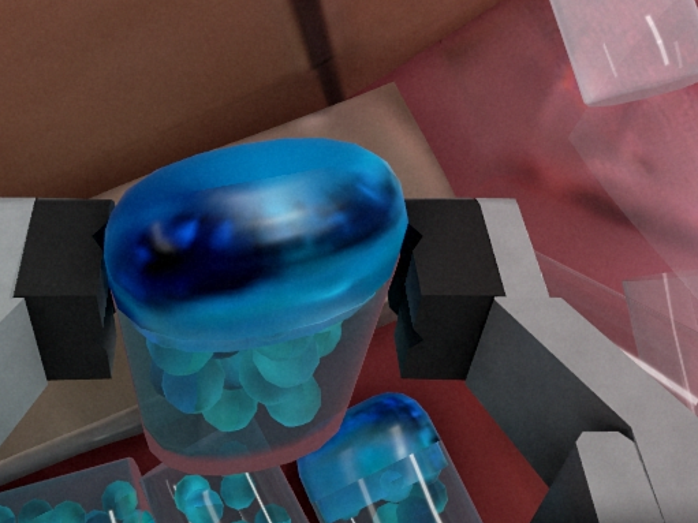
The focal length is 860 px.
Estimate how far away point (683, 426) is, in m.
0.08
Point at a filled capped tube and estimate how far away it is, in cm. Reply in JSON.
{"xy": [301, 385], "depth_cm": 11.7}
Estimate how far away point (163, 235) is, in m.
0.09
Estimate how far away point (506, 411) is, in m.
0.10
